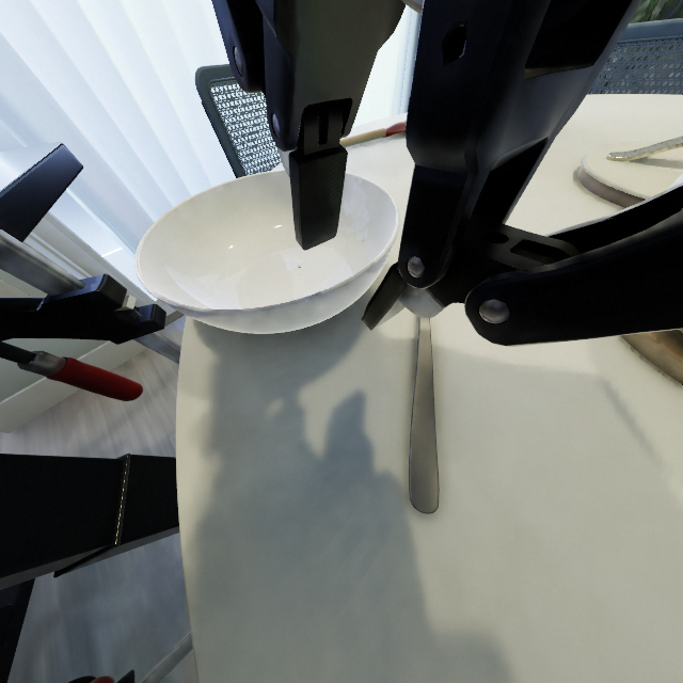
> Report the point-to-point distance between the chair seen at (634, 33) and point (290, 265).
1.196 m
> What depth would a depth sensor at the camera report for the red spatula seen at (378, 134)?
0.392 m
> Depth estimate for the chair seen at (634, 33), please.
0.544 m
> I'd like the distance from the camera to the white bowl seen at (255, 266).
0.189 m
